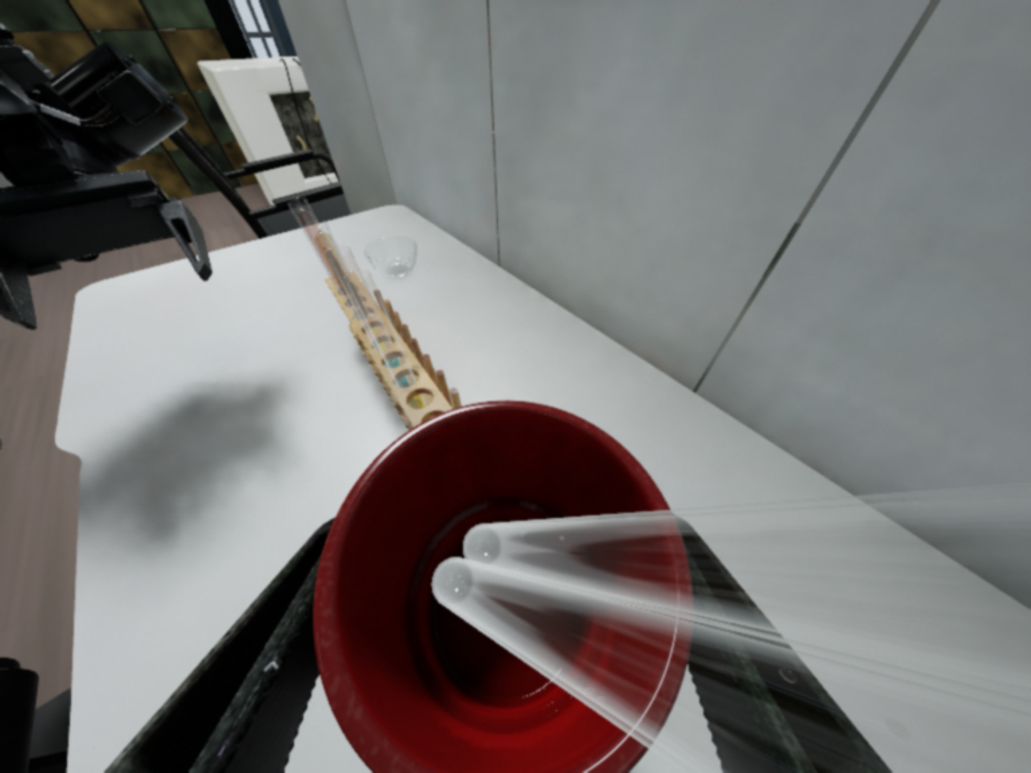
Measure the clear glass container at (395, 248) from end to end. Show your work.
Actual span ≈ 8.7 cm
Edges: (366, 256), (415, 256)
Apparent span = 415 − 366 = 49 px
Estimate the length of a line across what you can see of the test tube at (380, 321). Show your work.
Actual span ≈ 10.4 cm
Edges: (354, 270), (412, 385)
Apparent span = √((412 − 354)² + (385 − 270)²) = 129 px
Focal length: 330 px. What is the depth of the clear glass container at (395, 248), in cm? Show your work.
Depth = focal length × actual span ÷ apparent span = 330 × 8.7 ÷ 49 = 58.6 cm
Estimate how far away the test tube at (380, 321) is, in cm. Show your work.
Depth = focal length × actual span ÷ apparent span = 330 × 10.4 ÷ 129 = 26.6 cm
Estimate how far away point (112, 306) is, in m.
0.517
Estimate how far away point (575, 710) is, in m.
0.091
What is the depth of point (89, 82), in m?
0.257
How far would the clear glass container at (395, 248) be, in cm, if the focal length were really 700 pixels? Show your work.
Depth = focal length × actual span ÷ apparent span = 700 × 8.7 ÷ 49 = 124.3 cm
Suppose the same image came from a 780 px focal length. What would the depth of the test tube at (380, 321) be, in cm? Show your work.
Depth = focal length × actual span ÷ apparent span = 780 × 10.4 ÷ 129 = 62.9 cm
